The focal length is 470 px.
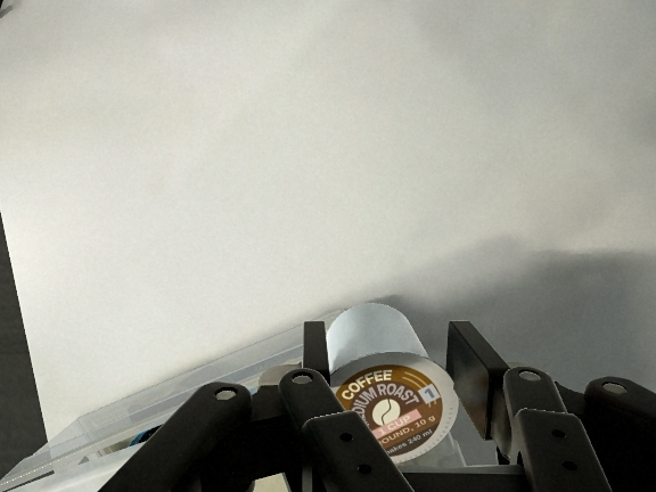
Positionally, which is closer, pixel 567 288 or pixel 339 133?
pixel 339 133

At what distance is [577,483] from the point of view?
79 millimetres

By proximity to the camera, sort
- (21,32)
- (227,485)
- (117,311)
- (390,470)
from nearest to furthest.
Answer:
(390,470)
(227,485)
(21,32)
(117,311)

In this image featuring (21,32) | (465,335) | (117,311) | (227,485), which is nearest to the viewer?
(227,485)

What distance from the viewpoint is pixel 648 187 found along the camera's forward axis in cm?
39.9

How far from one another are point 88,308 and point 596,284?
45.1 cm

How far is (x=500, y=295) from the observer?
423 mm

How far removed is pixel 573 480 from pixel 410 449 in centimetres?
9.5

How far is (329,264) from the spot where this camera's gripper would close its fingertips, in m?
0.25

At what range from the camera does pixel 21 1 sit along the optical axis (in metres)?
0.35

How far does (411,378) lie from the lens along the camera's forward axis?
158mm

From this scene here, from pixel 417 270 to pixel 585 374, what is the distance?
0.19 m

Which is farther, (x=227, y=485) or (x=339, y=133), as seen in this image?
(x=339, y=133)

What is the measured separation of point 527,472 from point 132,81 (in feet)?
1.24

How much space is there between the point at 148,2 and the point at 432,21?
0.21 m

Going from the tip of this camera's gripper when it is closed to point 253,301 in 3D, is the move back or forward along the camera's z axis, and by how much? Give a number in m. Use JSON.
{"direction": "forward", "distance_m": 0.253}

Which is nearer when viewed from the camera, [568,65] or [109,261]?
[568,65]

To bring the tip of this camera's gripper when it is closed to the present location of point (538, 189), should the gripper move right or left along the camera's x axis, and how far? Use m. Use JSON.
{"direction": "right", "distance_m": 0.155}

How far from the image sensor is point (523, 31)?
1.192 feet

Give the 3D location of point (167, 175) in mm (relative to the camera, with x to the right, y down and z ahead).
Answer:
(-132, -58, 388)

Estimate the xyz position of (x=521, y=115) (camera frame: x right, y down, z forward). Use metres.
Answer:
(0.153, -0.104, 0.381)

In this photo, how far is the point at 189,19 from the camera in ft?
1.17

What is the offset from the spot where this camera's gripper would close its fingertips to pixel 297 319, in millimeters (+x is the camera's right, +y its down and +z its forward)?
(-47, 31, 258)

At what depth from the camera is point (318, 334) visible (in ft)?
0.49

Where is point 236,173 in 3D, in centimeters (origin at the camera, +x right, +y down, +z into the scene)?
(-7.6, -5.9, 38.9)

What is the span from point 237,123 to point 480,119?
0.636 ft

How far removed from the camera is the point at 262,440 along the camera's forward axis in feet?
0.36
